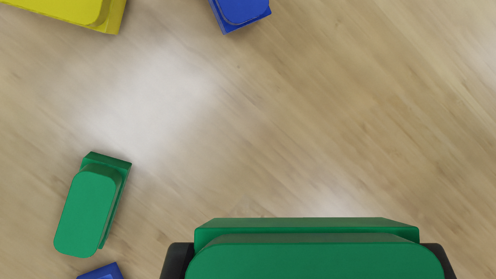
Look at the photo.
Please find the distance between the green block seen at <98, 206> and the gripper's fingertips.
0.205 m
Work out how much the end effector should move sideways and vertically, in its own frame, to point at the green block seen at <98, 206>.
0.131 m to the left / 0.083 m down
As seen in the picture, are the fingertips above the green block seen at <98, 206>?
no
